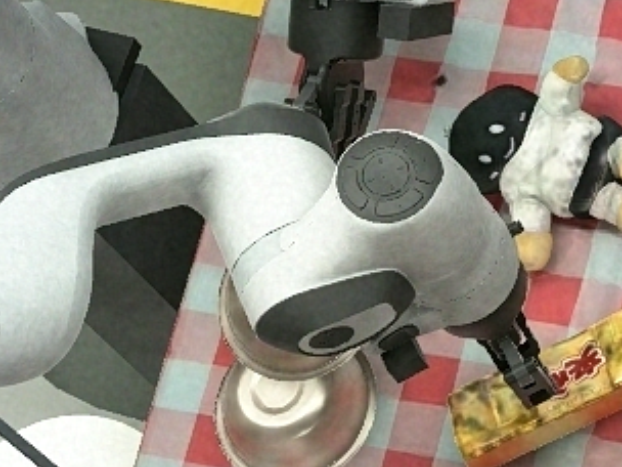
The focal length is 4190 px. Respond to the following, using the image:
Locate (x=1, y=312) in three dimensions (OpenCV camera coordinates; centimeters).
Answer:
(-19.8, 5.0, 269.2)

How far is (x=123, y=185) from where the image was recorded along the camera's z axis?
281.9 centimetres

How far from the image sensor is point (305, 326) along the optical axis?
2823 millimetres

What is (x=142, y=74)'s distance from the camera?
134.57 inches

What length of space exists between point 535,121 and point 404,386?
0.750 ft

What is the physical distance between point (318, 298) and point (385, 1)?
1.374 ft

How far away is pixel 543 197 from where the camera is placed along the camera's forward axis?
3.211 meters

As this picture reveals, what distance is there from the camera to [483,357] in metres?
3.225

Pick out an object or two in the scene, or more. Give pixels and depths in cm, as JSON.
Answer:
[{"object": "steel bowl", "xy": [260, 439], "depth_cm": 321.5}]

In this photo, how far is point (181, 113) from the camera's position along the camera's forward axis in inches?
137.63

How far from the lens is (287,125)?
9.425ft

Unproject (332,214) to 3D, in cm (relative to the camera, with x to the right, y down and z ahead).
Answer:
(1.4, -1.3, 279.8)

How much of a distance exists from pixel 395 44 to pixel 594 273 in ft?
0.884

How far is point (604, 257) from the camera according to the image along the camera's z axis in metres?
3.223

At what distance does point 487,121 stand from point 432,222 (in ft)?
1.429
